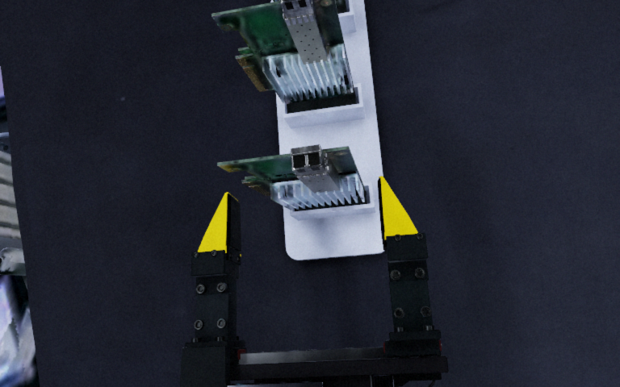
Please report the distance between the lens and the silver optical module at [302, 9].
Answer: Around 221 mm.
Quick check: how far is pixel [446, 237] from the silver optical module at [302, 9]?
Answer: Around 200 mm.
Can you measure pixel [446, 323] to pixel [256, 243]?
Answer: Around 154 mm.
Depth to pixel [446, 237], please.
Answer: Around 342 mm.
